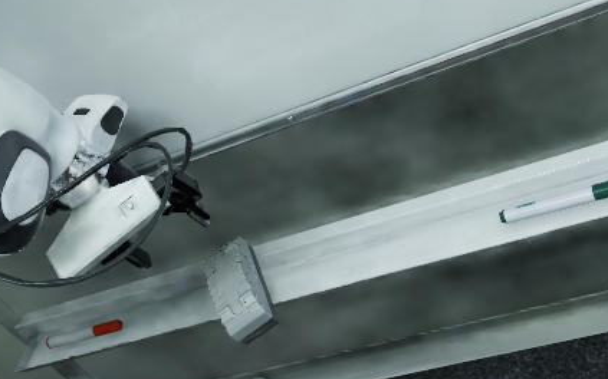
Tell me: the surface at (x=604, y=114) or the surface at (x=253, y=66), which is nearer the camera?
the surface at (x=253, y=66)

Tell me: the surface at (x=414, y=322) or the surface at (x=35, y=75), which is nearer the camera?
the surface at (x=35, y=75)

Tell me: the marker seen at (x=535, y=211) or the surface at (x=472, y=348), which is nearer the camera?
the marker seen at (x=535, y=211)

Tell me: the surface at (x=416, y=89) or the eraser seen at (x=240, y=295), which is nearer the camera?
the eraser seen at (x=240, y=295)

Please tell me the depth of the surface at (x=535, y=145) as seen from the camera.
1.39 meters

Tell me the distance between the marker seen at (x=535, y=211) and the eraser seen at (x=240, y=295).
0.37 meters

